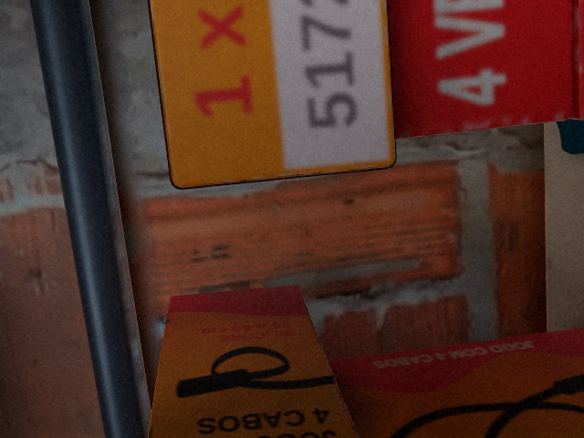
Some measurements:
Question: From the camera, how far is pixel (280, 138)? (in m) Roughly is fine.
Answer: 0.07 m.

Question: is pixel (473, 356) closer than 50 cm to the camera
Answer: Yes.

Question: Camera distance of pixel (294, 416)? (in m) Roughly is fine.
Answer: 0.18 m.

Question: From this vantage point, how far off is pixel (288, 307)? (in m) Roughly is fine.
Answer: 0.26 m.

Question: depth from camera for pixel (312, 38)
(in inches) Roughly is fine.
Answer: 3 in.

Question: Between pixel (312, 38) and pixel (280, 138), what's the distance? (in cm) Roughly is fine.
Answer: 1 cm.

